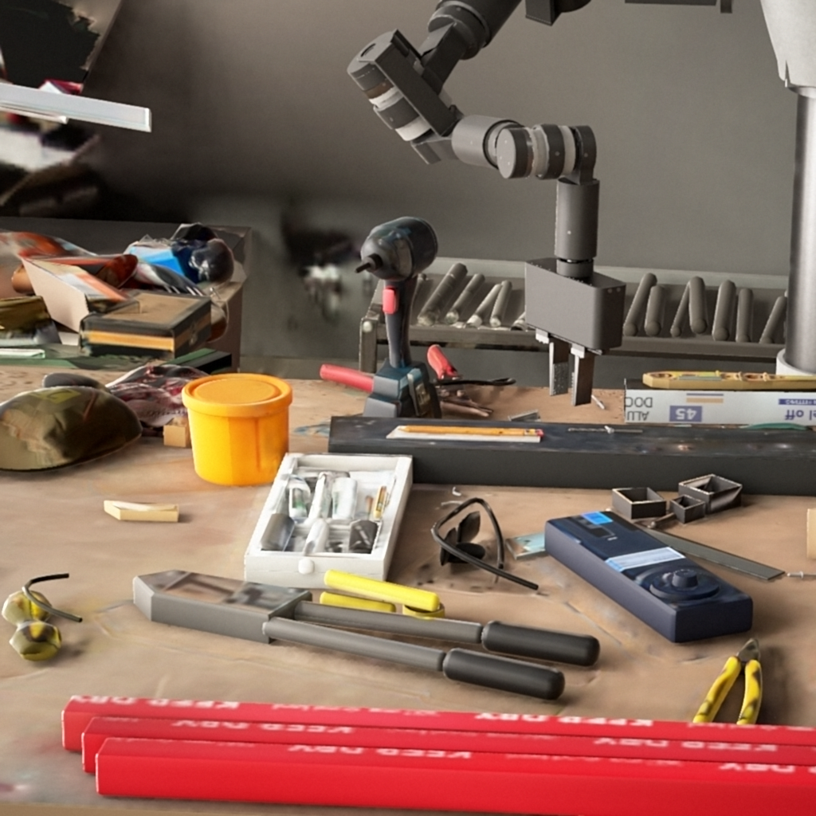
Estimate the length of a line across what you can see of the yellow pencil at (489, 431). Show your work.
True size ≈ 16.8 cm
Opposite edges: (397, 429), (543, 433)
Apparent size = sqrt((543 - 397)^2 + (433 - 429)^2) = 146 px
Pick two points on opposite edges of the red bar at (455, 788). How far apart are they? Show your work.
True size ≈ 5.1 cm
Opposite edges: (455, 810), (457, 752)
Apparent size = sqrt((457 - 455)^2 + (810 - 752)^2) = 58 px
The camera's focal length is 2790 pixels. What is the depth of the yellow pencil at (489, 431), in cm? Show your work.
Depth = focal length * true size / apparent size = 2790 * 16.8 / 146 = 321.0 cm
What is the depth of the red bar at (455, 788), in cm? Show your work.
Depth = focal length * true size / apparent size = 2790 * 5.1 / 58 = 245.3 cm
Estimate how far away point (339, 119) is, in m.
4.749
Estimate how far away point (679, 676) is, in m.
2.674
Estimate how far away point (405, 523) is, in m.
3.076
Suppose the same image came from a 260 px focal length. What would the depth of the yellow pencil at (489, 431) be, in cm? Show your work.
Depth = focal length * true size / apparent size = 260 * 16.8 / 146 = 29.9 cm
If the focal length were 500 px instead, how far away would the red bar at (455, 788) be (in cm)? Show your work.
Depth = focal length * true size / apparent size = 500 * 5.1 / 58 = 44.0 cm
